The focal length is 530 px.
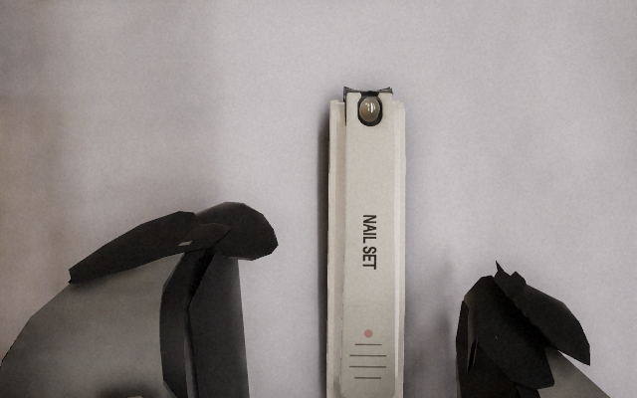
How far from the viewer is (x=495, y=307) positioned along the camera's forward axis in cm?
9.2

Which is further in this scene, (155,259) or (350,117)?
(350,117)

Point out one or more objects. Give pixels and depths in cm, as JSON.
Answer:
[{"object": "cream white nail clipper", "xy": [353, 174], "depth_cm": 10.5}]

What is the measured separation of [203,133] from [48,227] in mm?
40

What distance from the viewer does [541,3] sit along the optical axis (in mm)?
122

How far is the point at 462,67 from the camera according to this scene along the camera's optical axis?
12.1 centimetres

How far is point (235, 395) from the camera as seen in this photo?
81mm

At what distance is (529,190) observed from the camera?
119 mm

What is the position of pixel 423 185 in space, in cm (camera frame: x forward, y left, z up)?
(11.9, -2.4, 0.3)

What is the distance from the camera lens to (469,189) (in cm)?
11.9

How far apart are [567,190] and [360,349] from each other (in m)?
0.059

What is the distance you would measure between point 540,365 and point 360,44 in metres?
0.078

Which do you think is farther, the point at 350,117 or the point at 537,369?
the point at 350,117

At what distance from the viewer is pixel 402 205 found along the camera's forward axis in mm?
110

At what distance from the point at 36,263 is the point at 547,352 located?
105 millimetres

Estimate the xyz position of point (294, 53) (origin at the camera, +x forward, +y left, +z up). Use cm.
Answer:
(12.2, 0.6, 3.3)

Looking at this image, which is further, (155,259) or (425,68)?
(425,68)

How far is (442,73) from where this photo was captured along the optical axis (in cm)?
12.1
